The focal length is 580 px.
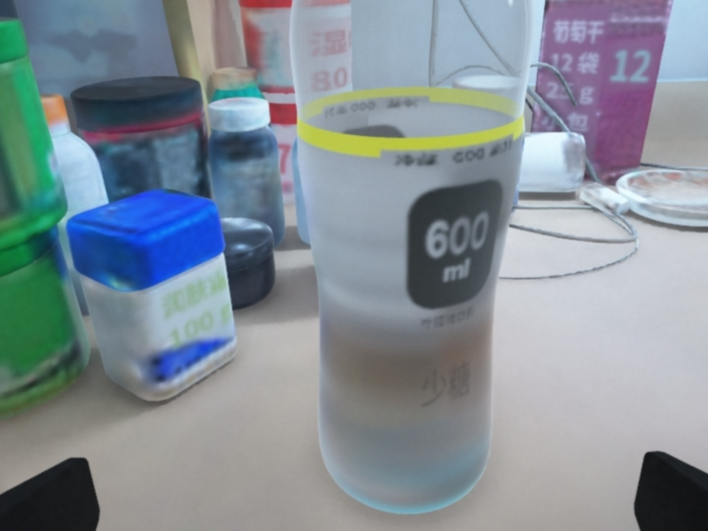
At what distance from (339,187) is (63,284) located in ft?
0.64

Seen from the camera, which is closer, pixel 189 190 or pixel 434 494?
pixel 434 494

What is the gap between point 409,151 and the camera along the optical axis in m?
0.16

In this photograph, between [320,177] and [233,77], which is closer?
[320,177]

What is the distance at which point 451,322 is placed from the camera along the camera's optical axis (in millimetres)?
188

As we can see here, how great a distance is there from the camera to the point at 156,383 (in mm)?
284

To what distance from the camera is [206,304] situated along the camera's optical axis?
0.29m

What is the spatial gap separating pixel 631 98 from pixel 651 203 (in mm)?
106

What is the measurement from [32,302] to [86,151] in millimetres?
105

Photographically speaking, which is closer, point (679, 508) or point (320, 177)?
point (679, 508)

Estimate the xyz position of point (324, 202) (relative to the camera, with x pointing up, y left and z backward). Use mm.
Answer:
(19, 9, -175)

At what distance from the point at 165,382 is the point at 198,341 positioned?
25 mm

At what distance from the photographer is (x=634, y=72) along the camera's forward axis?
1.638 feet

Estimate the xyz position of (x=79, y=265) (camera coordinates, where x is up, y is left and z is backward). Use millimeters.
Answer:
(0, 130, -274)

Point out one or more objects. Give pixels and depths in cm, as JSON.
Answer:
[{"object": "clear water bottle", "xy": [386, 217], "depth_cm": 16.6}, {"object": "white jar", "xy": [154, 360], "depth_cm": 27.8}]

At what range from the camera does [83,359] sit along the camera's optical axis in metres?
0.31

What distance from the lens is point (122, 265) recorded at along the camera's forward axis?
25.4 centimetres

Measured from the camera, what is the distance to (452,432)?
0.21 meters
